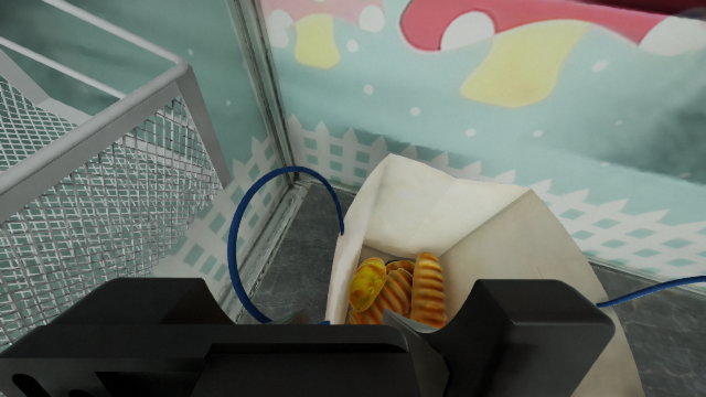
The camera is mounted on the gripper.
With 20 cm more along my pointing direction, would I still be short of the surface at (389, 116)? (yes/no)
yes
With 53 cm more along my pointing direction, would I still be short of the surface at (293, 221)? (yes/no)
no
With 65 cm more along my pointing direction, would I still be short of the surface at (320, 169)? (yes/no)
no
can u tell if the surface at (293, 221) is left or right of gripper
left
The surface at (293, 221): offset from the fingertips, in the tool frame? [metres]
left by 0.119 m, down by 0.114 m and forward by 0.327 m
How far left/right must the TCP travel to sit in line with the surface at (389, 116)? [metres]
right by 0.072 m
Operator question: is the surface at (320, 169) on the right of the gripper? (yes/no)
no
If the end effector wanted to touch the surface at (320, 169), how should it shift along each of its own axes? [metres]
left by 0.070 m, down by 0.030 m and forward by 0.437 m
